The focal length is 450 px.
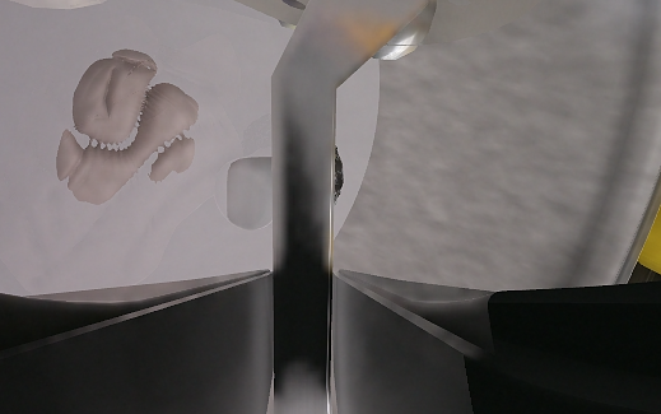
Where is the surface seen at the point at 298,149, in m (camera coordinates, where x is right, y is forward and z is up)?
(-0.005, 0.074, 0.009)

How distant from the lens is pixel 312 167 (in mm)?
75

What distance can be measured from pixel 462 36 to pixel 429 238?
149 mm

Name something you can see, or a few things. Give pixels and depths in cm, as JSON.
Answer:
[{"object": "slotted steel skimmer", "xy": [399, 14], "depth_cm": 8.0}]

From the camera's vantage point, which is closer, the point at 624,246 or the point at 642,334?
the point at 642,334

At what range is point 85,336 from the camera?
20mm

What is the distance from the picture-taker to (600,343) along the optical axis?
3.0 cm

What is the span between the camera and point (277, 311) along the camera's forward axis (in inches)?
3.05

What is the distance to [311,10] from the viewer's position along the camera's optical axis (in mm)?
77

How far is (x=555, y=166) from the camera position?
0.196 m

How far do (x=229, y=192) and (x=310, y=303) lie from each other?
0.438 ft

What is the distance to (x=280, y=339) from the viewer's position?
0.255 feet

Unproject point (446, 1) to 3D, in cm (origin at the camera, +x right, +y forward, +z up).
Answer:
(2.9, 11.4, 5.2)

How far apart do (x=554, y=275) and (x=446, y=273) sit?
1.87 inches

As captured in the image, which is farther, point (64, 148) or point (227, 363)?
point (64, 148)

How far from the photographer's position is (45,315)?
0.062ft

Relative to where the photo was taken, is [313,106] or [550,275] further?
[550,275]

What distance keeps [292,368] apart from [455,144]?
166mm
